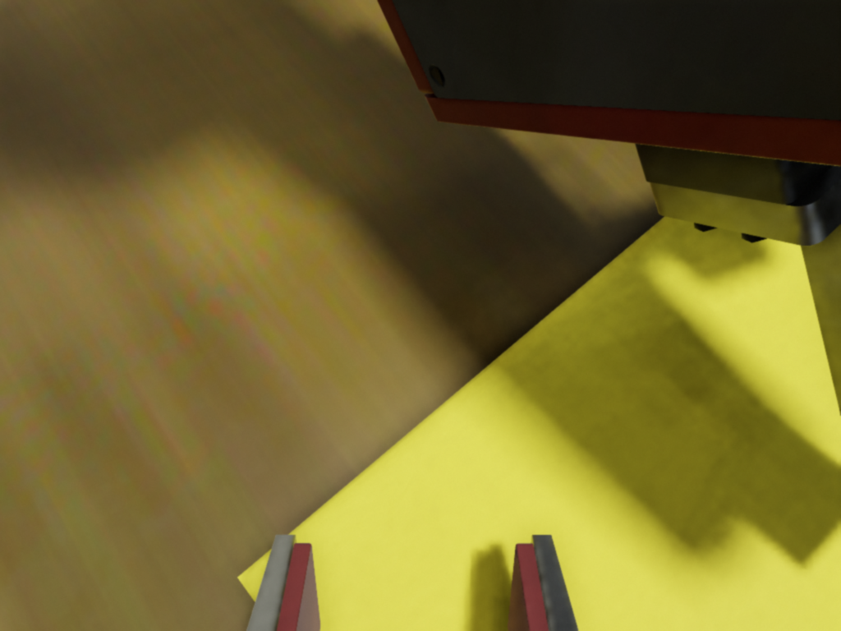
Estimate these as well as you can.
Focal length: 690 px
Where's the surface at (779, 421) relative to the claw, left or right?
Right

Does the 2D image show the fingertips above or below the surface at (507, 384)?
Below

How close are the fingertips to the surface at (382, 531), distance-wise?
2.5 cm

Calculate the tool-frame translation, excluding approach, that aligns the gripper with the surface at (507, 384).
2.2 cm to the right and 1.1 cm up

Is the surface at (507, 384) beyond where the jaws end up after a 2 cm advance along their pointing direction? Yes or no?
Yes

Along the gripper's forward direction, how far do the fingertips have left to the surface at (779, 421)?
4.2 cm

